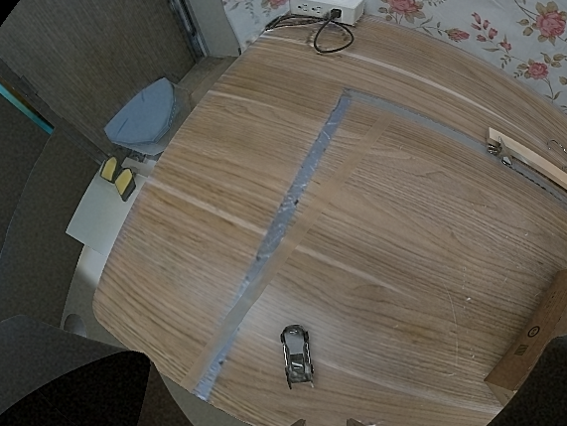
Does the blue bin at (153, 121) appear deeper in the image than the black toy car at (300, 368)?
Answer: Yes.
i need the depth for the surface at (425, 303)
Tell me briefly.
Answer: Somewhere near 256 mm.
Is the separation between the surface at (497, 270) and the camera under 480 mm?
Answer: Yes.
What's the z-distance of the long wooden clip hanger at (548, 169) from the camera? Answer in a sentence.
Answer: Its depth is about 267 mm.
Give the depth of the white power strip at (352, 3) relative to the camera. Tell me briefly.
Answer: Around 396 mm.
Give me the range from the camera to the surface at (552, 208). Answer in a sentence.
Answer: It's roughly 263 mm from the lens.
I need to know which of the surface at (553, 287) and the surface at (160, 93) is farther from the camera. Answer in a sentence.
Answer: The surface at (160, 93), it's more distant.
